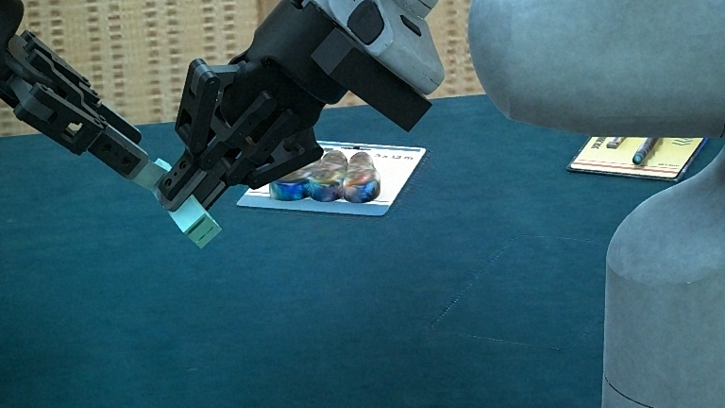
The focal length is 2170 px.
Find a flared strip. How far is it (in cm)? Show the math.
Location: (198, 229)
Opposite edges: (181, 205), (210, 239)
Span in the image = sqrt((210 - 181)^2 + (239 - 205)^2) = 45 px
Real span: about 3.1 cm
Distance = focal length * real span / span in the image = 2170 * 3.1 / 45 = 149.5 cm
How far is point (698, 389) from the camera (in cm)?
112.1
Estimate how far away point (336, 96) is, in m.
1.463
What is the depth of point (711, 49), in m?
1.056
